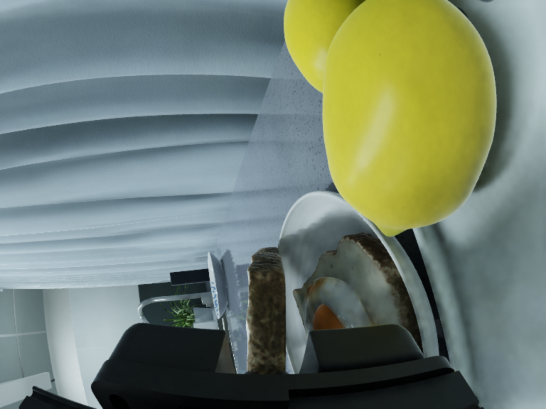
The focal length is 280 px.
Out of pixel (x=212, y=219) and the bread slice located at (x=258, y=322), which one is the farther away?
pixel (x=212, y=219)
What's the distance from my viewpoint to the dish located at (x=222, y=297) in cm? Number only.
88.1
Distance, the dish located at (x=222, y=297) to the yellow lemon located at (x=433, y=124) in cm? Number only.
90.5
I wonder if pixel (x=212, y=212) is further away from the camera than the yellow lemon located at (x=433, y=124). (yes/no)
yes
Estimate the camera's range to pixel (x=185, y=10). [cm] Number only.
24.4
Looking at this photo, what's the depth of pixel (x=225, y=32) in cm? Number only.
27.6
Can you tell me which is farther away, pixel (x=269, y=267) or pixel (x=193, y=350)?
pixel (x=269, y=267)
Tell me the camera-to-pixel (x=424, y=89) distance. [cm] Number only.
5.8
